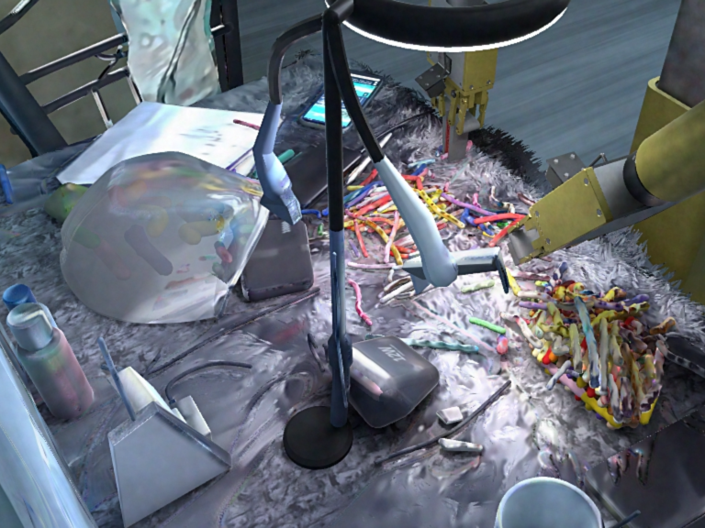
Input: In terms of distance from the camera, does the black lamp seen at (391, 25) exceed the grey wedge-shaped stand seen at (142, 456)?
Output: No.
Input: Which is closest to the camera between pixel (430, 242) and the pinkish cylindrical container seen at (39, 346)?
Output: Pixel (430, 242).
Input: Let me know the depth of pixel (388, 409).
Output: 65.7 cm.
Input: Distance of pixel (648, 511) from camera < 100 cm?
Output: Yes.
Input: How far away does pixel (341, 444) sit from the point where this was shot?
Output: 67.1 cm.
